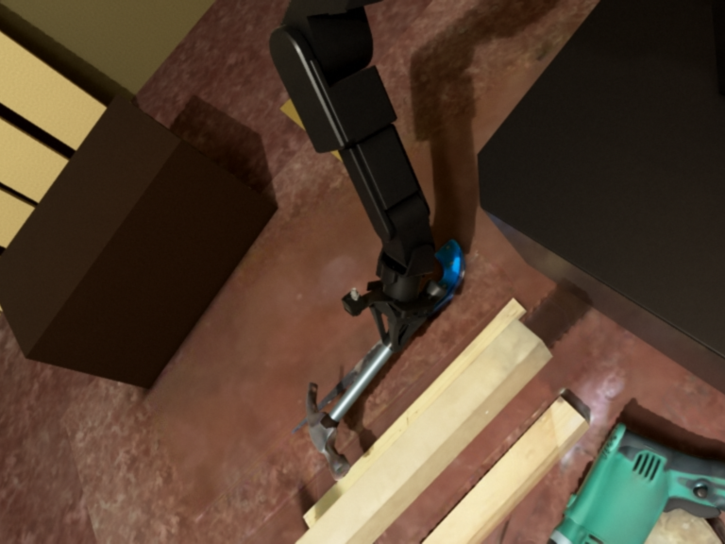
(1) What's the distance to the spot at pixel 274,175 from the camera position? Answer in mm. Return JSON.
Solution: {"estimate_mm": 1463}
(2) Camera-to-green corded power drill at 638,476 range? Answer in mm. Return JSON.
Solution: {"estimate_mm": 691}
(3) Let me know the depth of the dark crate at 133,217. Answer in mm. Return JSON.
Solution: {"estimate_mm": 1191}
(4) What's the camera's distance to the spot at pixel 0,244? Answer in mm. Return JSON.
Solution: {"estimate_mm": 1829}
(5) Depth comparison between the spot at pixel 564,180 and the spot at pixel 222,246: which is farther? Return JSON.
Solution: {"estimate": "spot at pixel 222,246"}
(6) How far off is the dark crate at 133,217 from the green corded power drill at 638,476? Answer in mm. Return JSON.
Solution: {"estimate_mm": 1002}
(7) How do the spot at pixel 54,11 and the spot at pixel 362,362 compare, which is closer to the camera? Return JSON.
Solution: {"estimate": "spot at pixel 362,362"}
